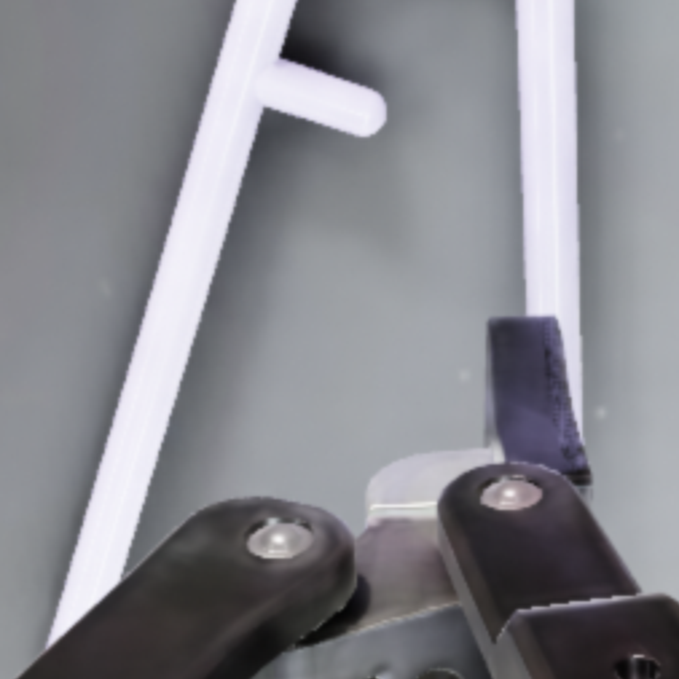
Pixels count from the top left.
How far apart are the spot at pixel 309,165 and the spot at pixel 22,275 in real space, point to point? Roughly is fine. 0.04 m.
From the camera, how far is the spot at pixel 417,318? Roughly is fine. 0.21 m.
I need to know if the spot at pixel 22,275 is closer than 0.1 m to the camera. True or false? False.
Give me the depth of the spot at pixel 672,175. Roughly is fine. 0.20 m.
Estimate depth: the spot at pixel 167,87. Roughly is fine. 0.20 m.
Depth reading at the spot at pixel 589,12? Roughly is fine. 0.19 m.
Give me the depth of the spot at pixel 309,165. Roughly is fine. 0.20 m.
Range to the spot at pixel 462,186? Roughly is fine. 0.20 m.
